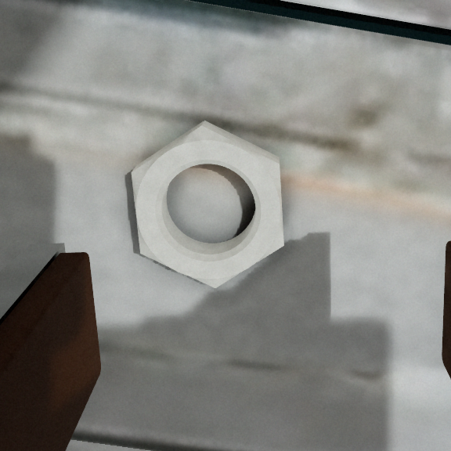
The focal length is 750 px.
fingertips to the hexagonal nut, forward component along the gripper's pointing direction only? (Unit: inches) Number only.
Answer:
1.5
fingertips to the spot at pixel column 226, row 3, forward component along the gripper's pointing direction only? (Unit: inches) Number only.
Answer:
2.0
Please estimate how far the spot at pixel column 227, row 261 lies ahead of the gripper tips along its pointing axis. (Unit: inches) Number only.
Answer:
1.5
